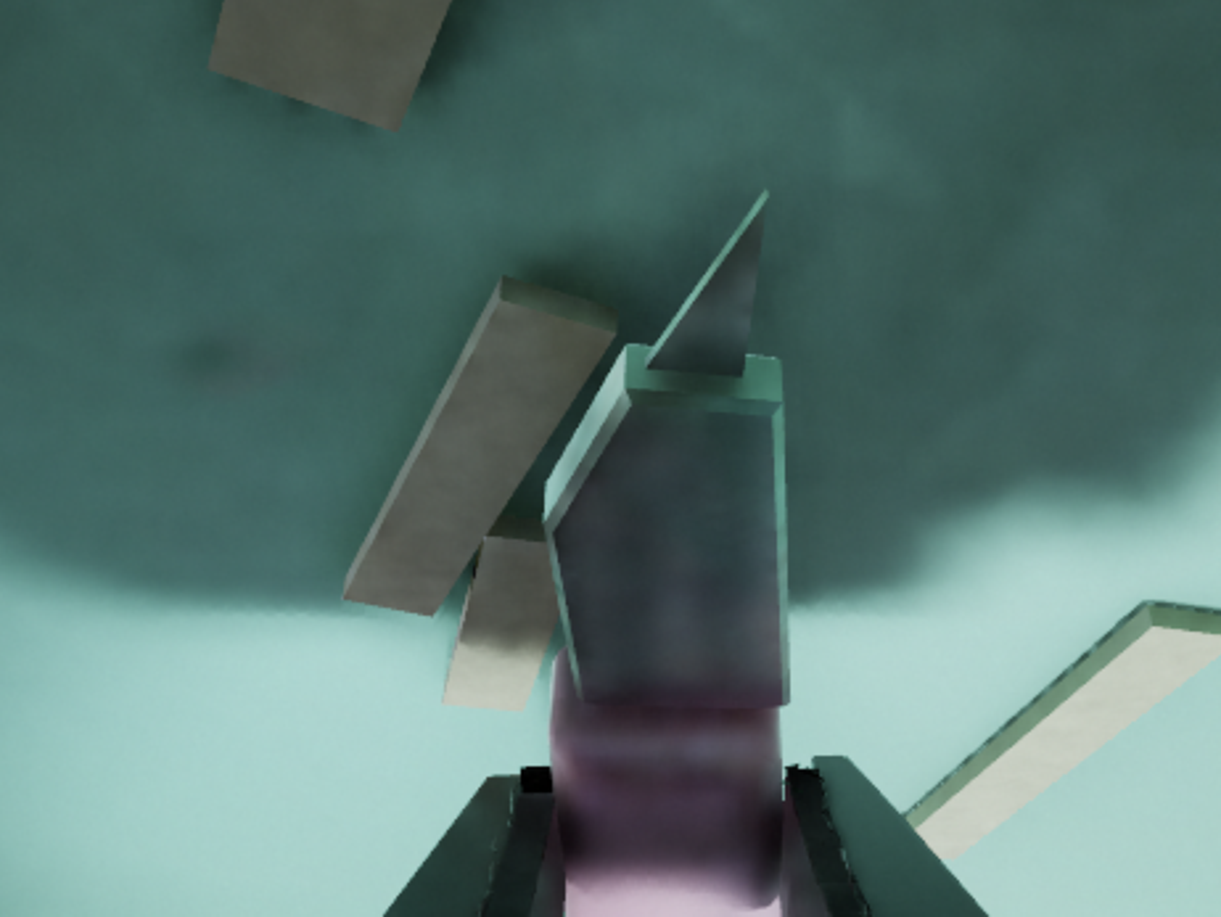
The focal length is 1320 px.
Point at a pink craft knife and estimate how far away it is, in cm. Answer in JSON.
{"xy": [627, 712], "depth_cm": 8.1}
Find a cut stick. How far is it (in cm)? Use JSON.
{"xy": [1047, 754], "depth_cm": 13.1}
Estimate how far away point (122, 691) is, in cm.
12.5
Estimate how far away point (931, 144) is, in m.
0.072
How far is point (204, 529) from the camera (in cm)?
10.3
